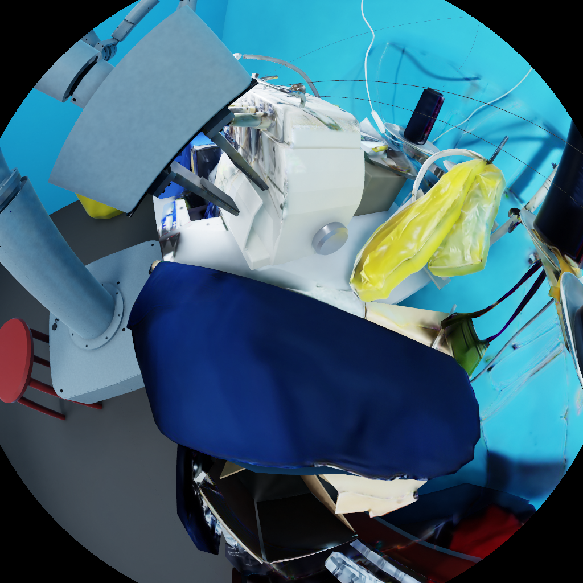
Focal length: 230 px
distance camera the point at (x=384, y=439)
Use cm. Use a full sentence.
The depth of the point at (x=384, y=439) is 17.3 centimeters.

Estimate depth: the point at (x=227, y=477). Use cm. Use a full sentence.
In camera coordinates, the point at (x=227, y=477) has a depth of 53.3 centimeters.

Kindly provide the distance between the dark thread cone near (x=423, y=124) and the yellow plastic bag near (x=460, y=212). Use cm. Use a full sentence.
A string stretched from the dark thread cone near (x=423, y=124) to the yellow plastic bag near (x=460, y=212) would measure 18.1 centimeters.

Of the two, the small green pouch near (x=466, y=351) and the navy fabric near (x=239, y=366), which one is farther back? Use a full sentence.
Checking the small green pouch near (x=466, y=351) against the navy fabric near (x=239, y=366), the farther from the camera turns out to be the small green pouch.

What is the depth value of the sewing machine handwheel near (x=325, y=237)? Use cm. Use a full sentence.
The sewing machine handwheel near (x=325, y=237) sits 26.9 centimeters from the camera.

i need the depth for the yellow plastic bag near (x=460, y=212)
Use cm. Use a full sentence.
Looking through the camera, the yellow plastic bag near (x=460, y=212) is about 21.2 centimeters away.

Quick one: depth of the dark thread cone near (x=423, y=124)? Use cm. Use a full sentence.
The photo places the dark thread cone near (x=423, y=124) at a depth of 25.6 centimeters.

